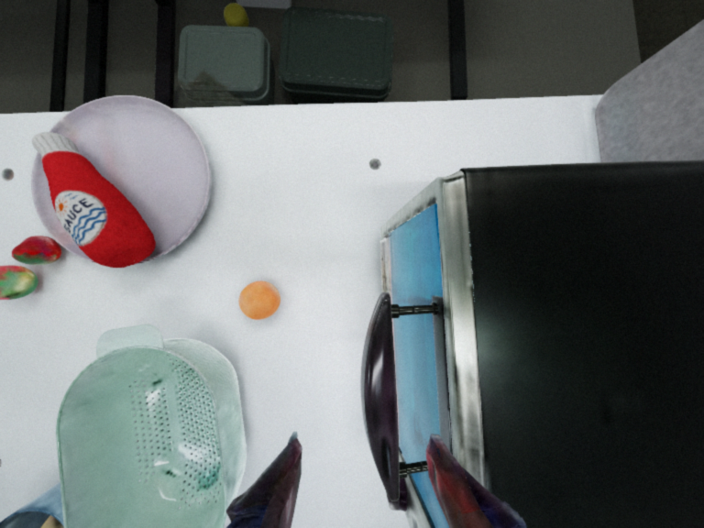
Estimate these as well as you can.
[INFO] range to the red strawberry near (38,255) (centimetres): 31.4
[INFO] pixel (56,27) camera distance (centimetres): 94.5
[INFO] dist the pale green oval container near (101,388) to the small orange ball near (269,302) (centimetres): 23.0
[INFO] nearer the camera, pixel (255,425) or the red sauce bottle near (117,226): red sauce bottle near (117,226)
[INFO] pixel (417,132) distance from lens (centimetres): 37.1
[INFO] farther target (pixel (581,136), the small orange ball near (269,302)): pixel (581,136)
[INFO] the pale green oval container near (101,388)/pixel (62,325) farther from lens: pixel (62,325)
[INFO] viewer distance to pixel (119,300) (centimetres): 34.4
